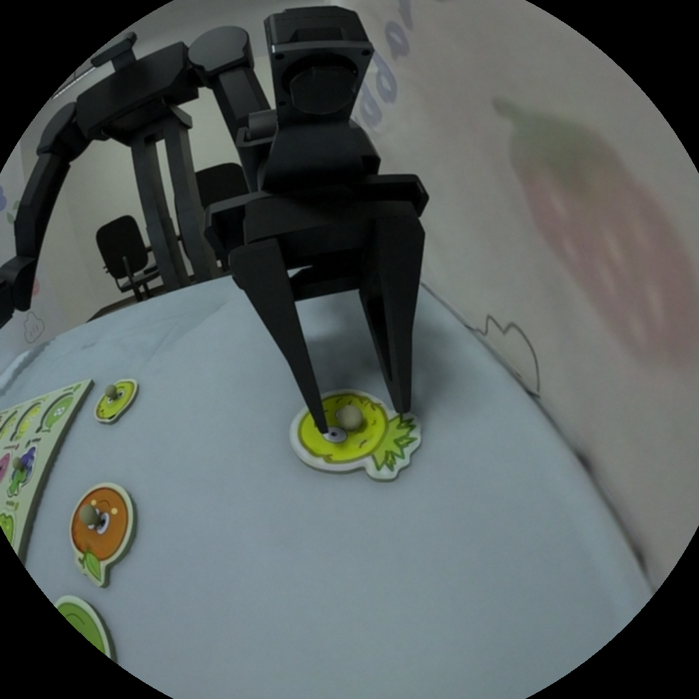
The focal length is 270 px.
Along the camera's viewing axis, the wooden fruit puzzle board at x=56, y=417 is 14.0cm out.
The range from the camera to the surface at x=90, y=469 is 10.5cm.
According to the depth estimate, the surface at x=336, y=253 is 15.4cm from the camera.
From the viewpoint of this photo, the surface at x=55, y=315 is 50.1cm away.
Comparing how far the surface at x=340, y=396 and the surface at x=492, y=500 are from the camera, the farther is the surface at x=340, y=396.
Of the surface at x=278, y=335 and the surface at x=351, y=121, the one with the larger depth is the surface at x=351, y=121.
